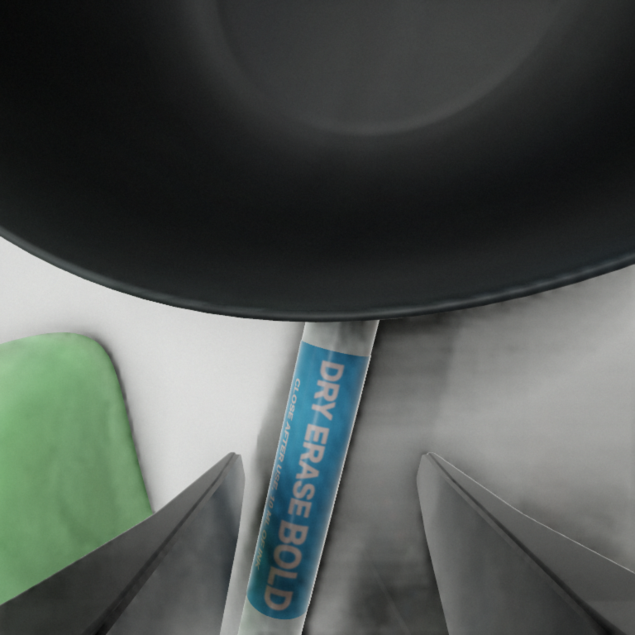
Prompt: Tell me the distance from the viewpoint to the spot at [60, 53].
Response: Approximately 10.2 centimetres.

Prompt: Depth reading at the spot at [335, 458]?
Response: Estimated at 10.7 centimetres.

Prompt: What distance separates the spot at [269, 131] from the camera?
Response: Close to 11.7 centimetres.

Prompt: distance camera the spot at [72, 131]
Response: It's about 9.4 centimetres away.

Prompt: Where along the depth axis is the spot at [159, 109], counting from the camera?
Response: Estimated at 11.2 centimetres.

